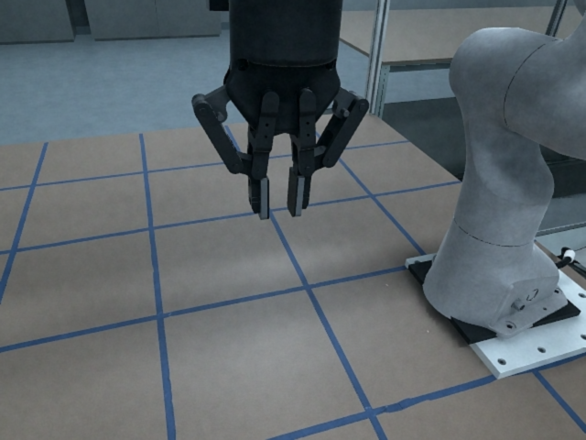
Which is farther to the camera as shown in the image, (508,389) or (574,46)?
(508,389)

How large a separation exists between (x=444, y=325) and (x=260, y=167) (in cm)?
47.7

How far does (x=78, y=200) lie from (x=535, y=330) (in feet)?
2.92

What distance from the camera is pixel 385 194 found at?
39.22 inches

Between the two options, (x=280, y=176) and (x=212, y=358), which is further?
(x=280, y=176)

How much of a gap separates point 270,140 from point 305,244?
529mm

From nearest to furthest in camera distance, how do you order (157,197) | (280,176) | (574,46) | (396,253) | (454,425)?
(574,46) → (454,425) → (396,253) → (157,197) → (280,176)

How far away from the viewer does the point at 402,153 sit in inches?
46.33

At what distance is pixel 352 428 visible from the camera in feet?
1.76

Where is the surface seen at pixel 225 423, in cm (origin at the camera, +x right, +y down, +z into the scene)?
(-8.2, 24.8, 53.6)

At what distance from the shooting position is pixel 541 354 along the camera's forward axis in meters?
0.62

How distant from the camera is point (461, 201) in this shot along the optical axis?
60.4cm

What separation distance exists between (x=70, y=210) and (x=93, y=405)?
0.48 m

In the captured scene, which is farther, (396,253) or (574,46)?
(396,253)

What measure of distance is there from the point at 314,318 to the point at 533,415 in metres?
0.31

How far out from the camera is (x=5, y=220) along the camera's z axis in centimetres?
86.6

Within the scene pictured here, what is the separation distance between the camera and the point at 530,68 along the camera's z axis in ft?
1.56

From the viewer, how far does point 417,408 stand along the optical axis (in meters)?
0.56

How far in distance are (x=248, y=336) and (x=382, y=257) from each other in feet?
0.99

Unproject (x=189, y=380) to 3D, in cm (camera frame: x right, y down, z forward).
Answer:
(-13.8, 21.4, 58.3)

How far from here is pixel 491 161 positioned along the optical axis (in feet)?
1.82

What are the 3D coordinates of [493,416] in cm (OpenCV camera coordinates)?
(25.3, 24.9, 55.5)

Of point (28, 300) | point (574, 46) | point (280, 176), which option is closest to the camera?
point (574, 46)
